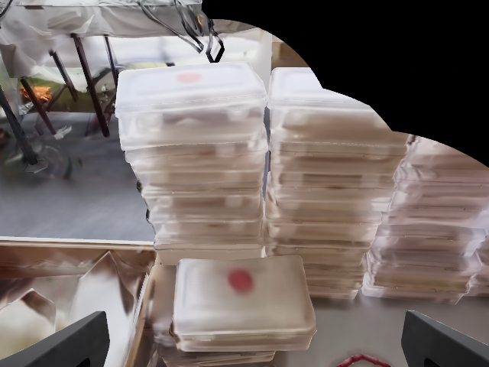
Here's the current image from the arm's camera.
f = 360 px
The point at column 440, row 189 is on the left or the right of the end effector?
I'd say right.
Is the point at column 216, row 135 located on the left relative to the gripper in this image? (Y/N)
Y
After going 8 inches forward, am I still short of the translucent box located at column 259, row 317? (Y/N)
N
Relative to the claw's center line in the wrist camera, how far up or down is the point at column 216, row 135?
Target offset 1.4 inches up.
Along the approach direction, how far is the point at column 440, row 189 past the fingertips?
7.1 inches from the fingertips.
Is the point at column 215, row 237 less than 20 inches from where the fingers end? (Y/N)
Y
